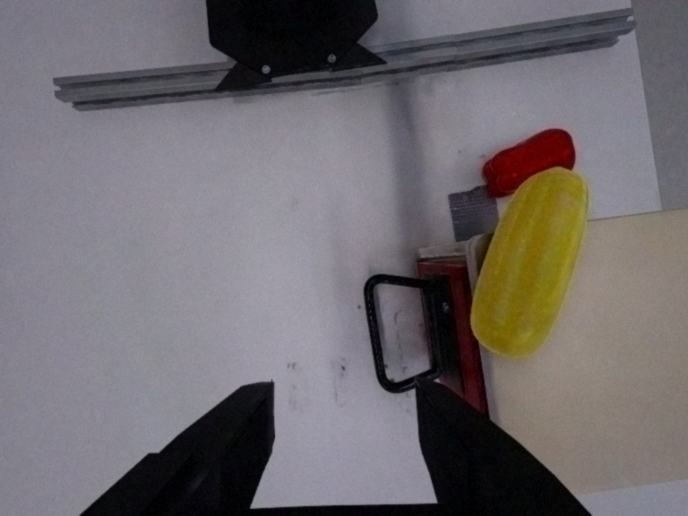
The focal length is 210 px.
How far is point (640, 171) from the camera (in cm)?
22.5
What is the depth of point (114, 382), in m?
0.221
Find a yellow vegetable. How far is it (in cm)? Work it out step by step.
Location: (530, 281)
Edge pixels: (498, 353), (564, 168)
Apparent size = sqrt((564 - 498)**2 + (353 - 168)**2) = 196 px
Real size ~ 8.7 cm
Distance = focal length * real size / apparent size = 210 * 8.7 / 196 = 9.3 cm
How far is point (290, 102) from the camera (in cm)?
22.8
